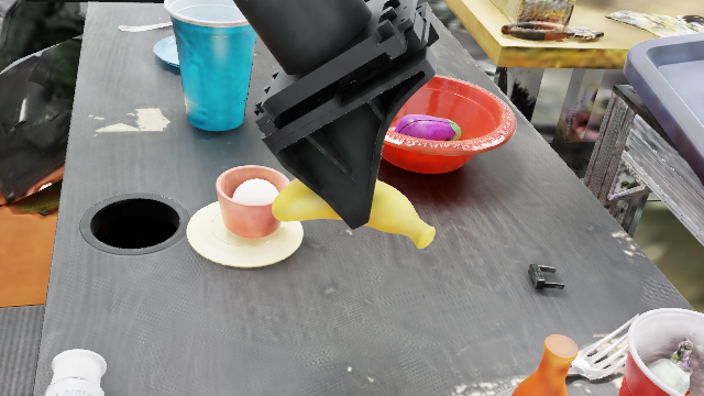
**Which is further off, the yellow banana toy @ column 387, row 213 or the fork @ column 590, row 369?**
The fork

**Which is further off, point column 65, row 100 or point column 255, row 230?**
Point column 65, row 100

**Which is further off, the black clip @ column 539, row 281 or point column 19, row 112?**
Point column 19, row 112

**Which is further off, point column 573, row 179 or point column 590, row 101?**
Point column 590, row 101

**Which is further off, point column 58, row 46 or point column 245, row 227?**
Point column 58, row 46

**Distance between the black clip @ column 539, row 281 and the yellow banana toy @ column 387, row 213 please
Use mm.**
209 mm

